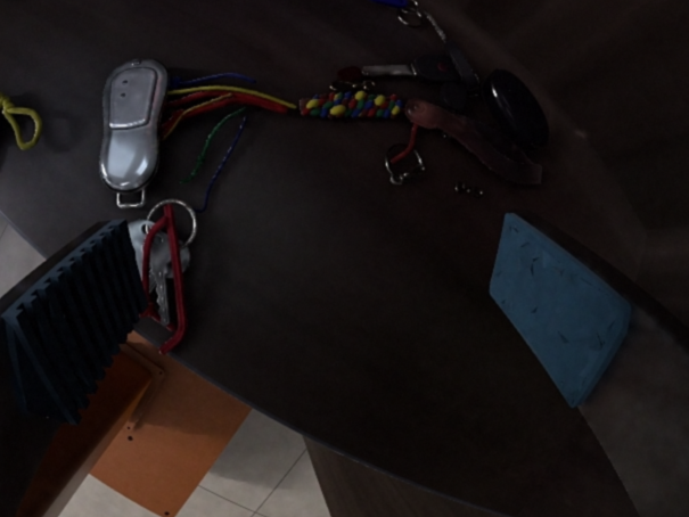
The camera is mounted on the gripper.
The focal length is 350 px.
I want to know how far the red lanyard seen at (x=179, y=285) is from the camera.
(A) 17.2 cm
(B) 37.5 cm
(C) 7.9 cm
(A)
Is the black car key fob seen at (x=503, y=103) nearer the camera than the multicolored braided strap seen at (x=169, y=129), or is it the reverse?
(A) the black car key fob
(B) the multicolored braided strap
(B)
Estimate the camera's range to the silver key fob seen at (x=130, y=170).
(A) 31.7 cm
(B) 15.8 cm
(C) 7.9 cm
(B)
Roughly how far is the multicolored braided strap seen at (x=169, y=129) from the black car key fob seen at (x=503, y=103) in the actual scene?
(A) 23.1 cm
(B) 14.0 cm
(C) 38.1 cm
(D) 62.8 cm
(A)
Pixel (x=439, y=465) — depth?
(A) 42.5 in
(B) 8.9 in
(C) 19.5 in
(B)
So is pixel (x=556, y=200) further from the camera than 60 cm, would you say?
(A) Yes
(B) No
(B)
